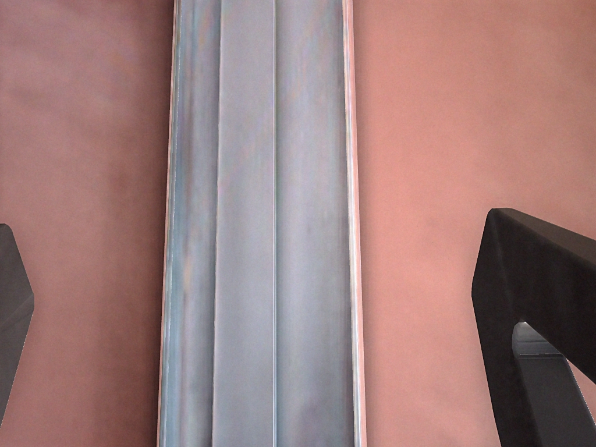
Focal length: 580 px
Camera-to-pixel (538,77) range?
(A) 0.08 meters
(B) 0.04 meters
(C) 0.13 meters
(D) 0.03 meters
C
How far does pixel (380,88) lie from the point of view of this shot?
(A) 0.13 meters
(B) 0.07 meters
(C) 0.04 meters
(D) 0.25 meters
A
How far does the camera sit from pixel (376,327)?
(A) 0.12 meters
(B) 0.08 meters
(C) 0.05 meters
A
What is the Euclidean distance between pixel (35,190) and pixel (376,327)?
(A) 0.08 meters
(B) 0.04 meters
A
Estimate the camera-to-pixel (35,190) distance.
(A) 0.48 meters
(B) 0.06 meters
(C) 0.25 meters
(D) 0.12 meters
D
